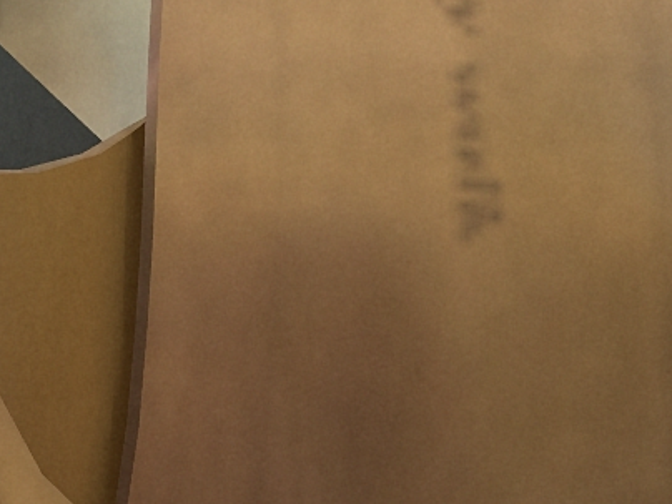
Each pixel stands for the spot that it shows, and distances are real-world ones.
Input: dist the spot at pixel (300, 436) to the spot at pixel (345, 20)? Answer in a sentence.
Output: The 3D distance between the spot at pixel (300, 436) and the spot at pixel (345, 20) comes to 4.5 centimetres.
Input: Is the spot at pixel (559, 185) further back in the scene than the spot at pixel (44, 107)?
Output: Nope.
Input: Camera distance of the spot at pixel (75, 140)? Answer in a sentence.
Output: From the viewpoint of this photo, the spot at pixel (75, 140) is 108.5 centimetres away.
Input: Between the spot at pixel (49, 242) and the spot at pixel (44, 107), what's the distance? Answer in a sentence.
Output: As the crow flies, the spot at pixel (49, 242) to the spot at pixel (44, 107) is 95.8 centimetres.
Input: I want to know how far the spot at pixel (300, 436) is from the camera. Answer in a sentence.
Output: From the viewpoint of this photo, the spot at pixel (300, 436) is 11.4 centimetres away.
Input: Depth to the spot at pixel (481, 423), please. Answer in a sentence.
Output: The distance from the camera to the spot at pixel (481, 423) is 11.2 centimetres.
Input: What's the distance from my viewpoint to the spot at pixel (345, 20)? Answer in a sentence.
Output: In camera coordinates, the spot at pixel (345, 20) has a depth of 12.1 centimetres.
